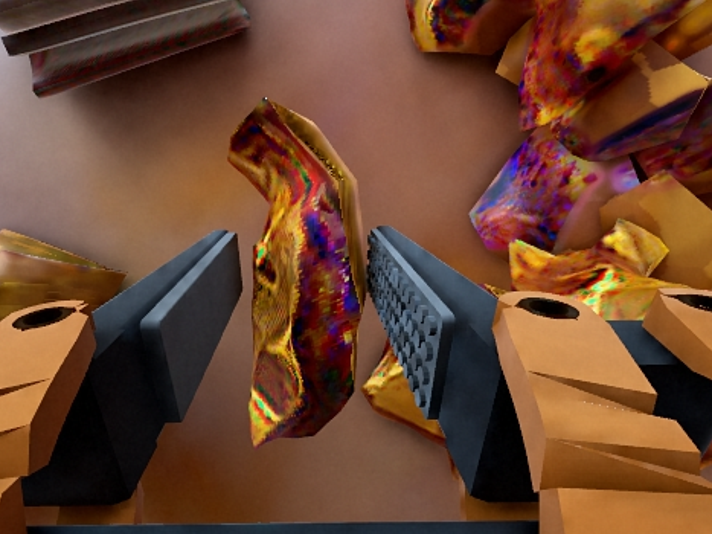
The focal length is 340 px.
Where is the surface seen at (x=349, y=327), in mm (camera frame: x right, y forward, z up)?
(-3, 96, -18)

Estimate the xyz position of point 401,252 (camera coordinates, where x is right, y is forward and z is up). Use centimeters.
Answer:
(0.9, 8.4, 0.3)

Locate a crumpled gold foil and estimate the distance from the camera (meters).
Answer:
(287, 266), 0.097 meters

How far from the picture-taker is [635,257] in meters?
0.17

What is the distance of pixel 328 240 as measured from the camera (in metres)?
0.10

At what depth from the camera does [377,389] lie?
0.18 meters

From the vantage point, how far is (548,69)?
0.506ft

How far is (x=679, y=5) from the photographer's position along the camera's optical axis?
15.3cm

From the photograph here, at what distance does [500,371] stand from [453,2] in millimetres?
189

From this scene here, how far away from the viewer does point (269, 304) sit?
4.12 inches

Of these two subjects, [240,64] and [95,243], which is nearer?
[95,243]

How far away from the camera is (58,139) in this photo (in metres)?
0.16

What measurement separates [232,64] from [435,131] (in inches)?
4.43

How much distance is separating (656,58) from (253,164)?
184 mm

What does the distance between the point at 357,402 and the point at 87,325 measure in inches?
6.53

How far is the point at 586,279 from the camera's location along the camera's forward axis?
0.15m

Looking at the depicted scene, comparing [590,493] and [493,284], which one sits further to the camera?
[493,284]

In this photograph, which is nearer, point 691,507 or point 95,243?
point 691,507
